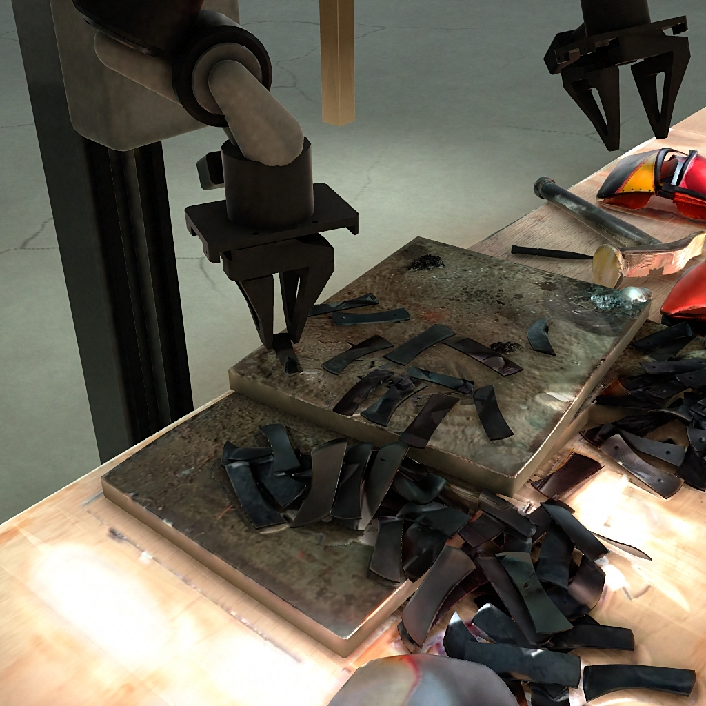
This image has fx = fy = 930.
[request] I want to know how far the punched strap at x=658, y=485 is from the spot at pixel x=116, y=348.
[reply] approximately 71.6 centimeters
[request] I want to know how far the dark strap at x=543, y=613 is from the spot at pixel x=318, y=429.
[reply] approximately 21.0 centimeters
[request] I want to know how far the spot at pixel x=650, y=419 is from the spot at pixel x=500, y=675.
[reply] approximately 25.5 centimeters
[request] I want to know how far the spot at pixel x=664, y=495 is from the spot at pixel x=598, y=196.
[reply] approximately 47.8 centimeters
